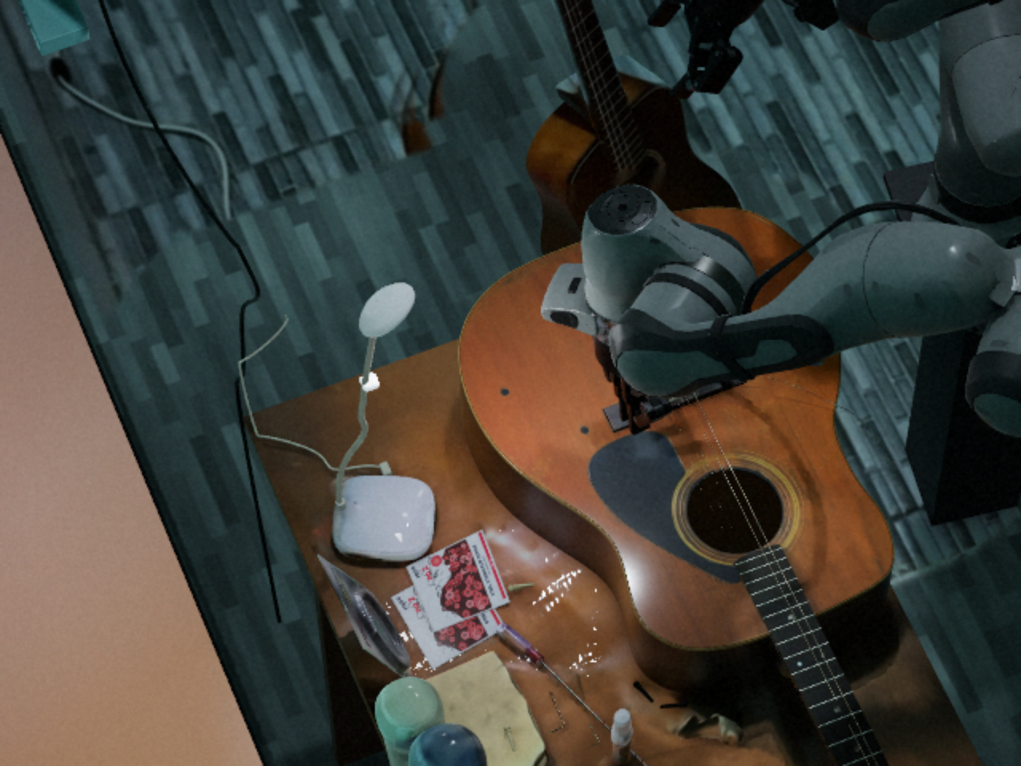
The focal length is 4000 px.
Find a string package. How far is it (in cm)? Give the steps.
Location: (445, 600)
Edge pixels: (419, 596), (496, 566)
Size in the image = sqrt((496 - 419)^2 + (596 - 566)^2) = 83 px
Actual size: about 9.0 cm
Distance = focal length * actual size / size in the image = 4000 * 9.0 / 83 = 433.7 cm
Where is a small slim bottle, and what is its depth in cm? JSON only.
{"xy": [624, 722], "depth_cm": 412.1}
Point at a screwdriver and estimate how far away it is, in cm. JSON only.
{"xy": [511, 635], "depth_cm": 426.8}
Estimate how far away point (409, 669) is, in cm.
424.5
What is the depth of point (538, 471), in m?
4.249
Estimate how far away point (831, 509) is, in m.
4.234
